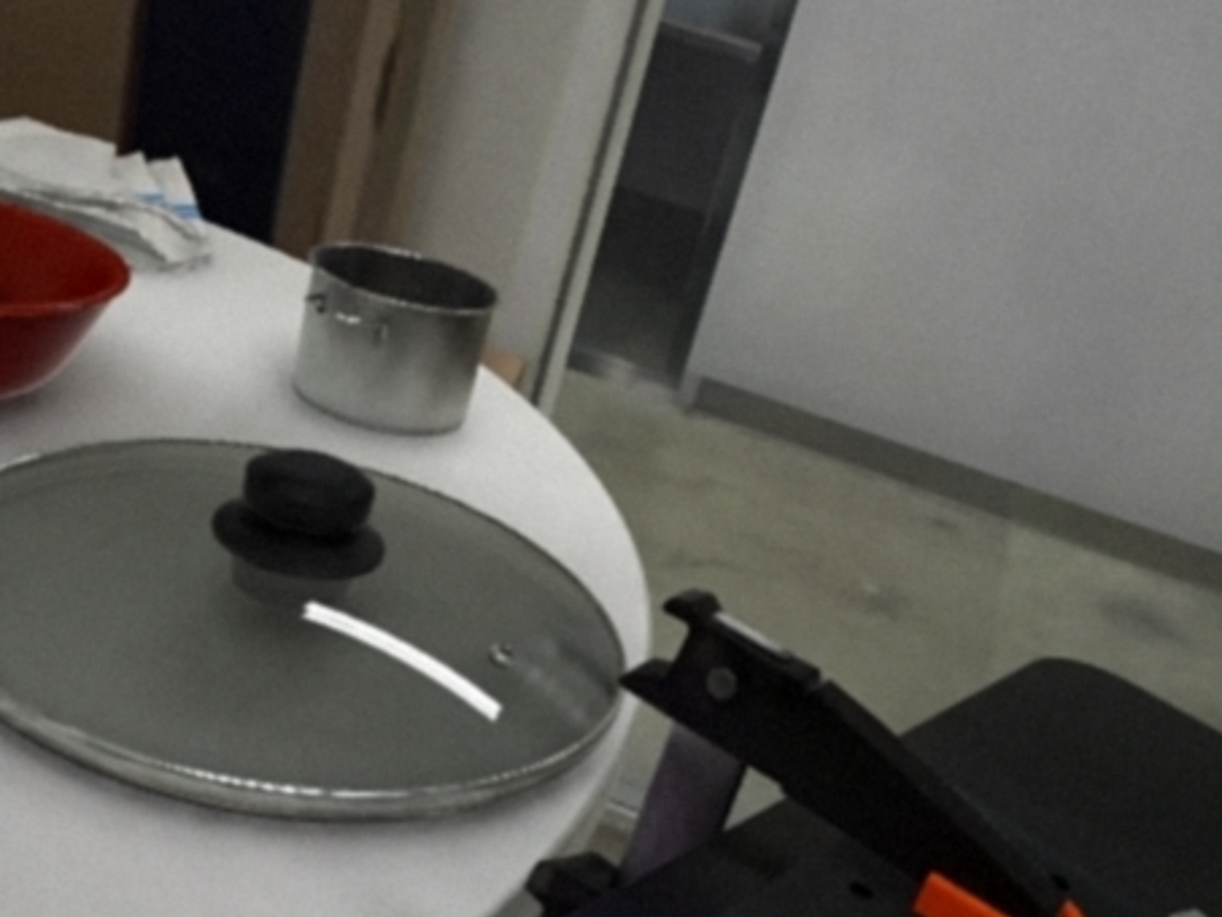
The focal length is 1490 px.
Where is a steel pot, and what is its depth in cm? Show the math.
Location: (392, 354)
Edge pixels: (302, 319), (479, 363)
Apparent size = sqrt((479 - 302)^2 + (363 - 319)^2) = 182 px
Actual size: about 8.7 cm
Distance from the camera = focal length * actual size / apparent size = 1490 * 8.7 / 182 = 71.2 cm
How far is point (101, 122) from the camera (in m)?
1.290
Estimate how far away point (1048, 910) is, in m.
0.292
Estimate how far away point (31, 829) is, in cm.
39.2
